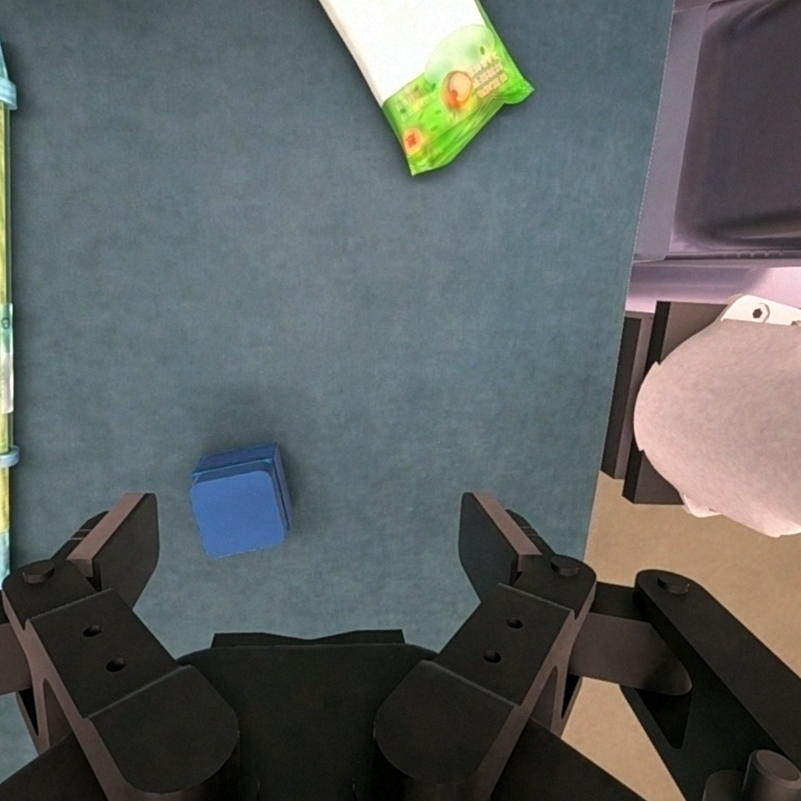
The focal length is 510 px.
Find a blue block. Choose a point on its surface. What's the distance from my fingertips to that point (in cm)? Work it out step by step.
Where the fingertips would meet: at (311, 515), depth ≈ 15.0 cm
Blue block: at (254, 481), depth ≈ 36.1 cm
Ahead = object depth − fingertip depth = 36.1 − 15.0 = 21.1 cm
Right of the fingertips ≈ -5.6 cm
Down from the fingertips ≈ 2.6 cm
Total distance = √(ahead² + right² + down²) = √(21.1² + (-5.6)² + 2.6²) = 22.0 cm
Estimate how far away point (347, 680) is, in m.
0.07
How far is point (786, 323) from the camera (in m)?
0.40
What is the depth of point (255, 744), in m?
0.06
